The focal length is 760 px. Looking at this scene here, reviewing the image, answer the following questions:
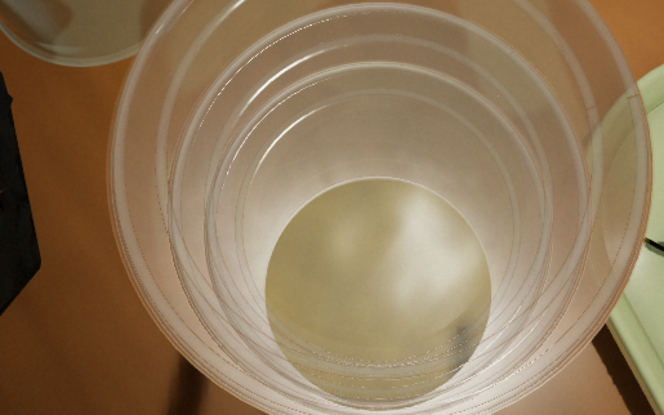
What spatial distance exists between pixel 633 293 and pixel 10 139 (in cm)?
24.1

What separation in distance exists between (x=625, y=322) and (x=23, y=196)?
0.740ft

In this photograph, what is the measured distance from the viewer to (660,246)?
274 millimetres

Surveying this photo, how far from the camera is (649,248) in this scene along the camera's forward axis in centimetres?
27.6

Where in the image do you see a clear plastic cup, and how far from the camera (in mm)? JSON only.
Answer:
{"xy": [352, 286], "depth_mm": 95}

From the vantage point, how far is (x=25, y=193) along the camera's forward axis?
9.0 centimetres

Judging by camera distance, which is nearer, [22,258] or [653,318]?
[22,258]

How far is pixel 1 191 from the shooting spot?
8.6cm

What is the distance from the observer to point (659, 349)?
270mm

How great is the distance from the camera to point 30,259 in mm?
92

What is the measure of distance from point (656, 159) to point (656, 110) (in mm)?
20

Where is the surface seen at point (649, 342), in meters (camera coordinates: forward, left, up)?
(0.271, -0.115, -0.049)

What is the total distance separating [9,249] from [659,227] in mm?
246

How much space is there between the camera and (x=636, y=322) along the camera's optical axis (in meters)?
0.270

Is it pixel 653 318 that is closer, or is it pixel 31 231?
pixel 31 231

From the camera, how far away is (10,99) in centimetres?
8.7

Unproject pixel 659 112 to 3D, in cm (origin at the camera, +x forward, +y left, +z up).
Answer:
(28.8, -12.6, 3.6)
